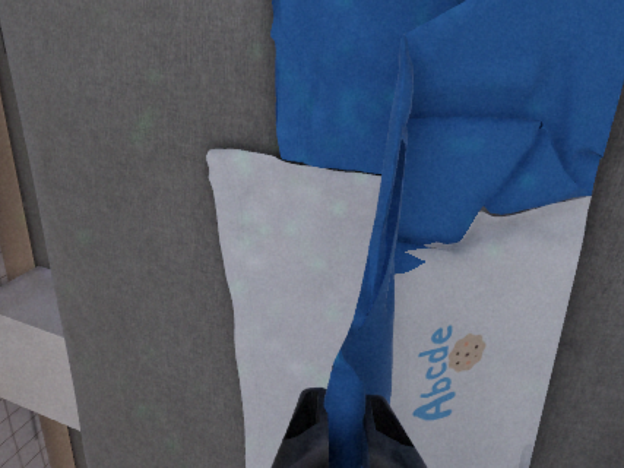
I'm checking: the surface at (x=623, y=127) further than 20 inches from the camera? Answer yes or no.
no
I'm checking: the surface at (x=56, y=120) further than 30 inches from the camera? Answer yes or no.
no
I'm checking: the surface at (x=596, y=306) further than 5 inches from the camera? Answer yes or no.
yes
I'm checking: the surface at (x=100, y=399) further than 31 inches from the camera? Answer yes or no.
no
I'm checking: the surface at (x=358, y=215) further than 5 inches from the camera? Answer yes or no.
yes
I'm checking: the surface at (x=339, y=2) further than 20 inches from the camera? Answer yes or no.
no
